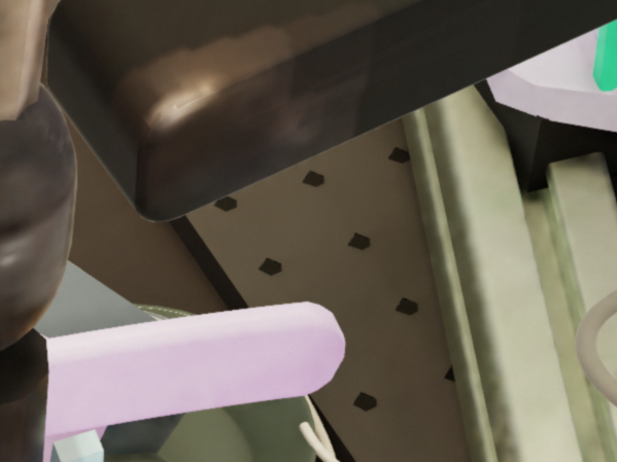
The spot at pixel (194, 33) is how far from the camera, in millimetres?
563

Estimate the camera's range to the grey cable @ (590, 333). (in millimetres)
765

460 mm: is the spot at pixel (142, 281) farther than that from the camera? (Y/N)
Y

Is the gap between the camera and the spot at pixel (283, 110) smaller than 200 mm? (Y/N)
N

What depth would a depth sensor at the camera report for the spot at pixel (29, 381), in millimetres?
541

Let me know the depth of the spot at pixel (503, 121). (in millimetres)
861

